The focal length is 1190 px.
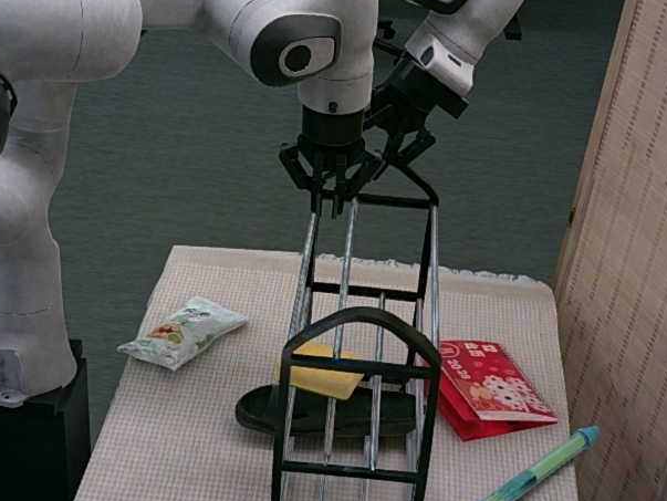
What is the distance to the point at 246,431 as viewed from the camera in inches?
70.14

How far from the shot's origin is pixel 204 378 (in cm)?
188.8

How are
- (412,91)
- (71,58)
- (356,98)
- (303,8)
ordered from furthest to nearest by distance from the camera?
(412,91), (356,98), (303,8), (71,58)

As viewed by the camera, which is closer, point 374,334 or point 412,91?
point 412,91

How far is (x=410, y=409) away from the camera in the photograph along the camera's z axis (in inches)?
69.90

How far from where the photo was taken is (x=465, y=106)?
4.983 feet

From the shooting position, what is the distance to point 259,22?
1.287 meters

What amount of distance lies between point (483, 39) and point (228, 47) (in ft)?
1.218

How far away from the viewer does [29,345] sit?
1.755 m

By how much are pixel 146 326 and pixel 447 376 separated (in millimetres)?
515

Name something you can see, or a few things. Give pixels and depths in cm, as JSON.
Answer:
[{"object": "white snack bag", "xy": [187, 334], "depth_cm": 192.2}, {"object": "red desk calendar", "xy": [476, 396], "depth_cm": 182.5}, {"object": "shoe rack", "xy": [415, 341], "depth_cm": 134.5}]

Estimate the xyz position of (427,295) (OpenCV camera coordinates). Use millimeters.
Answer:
(170, 82, 2147)

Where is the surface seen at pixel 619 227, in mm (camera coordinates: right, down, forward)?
(491, -40, 2041)

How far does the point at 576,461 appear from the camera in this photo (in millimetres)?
2203

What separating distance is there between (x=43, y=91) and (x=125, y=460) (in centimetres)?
53.7

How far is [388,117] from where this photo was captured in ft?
5.189

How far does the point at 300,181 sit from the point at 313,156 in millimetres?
41

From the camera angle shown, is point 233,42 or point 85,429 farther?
point 85,429
